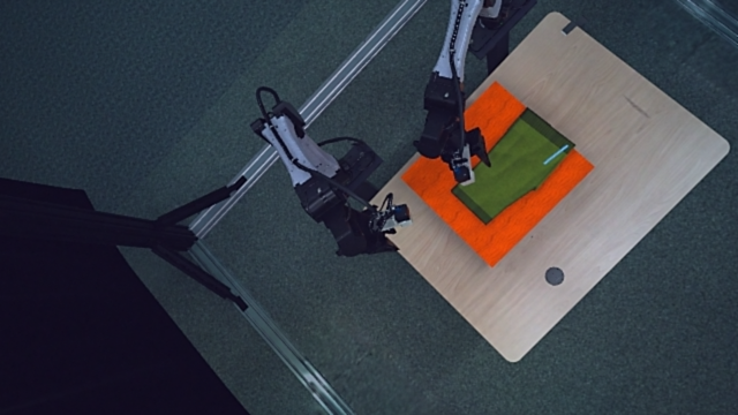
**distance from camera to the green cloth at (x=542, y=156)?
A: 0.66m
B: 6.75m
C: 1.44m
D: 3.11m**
C: 1.44m

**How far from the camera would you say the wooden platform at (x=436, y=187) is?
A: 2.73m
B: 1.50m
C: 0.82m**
B: 1.50m

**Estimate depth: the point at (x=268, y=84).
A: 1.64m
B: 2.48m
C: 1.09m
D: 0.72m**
B: 2.48m

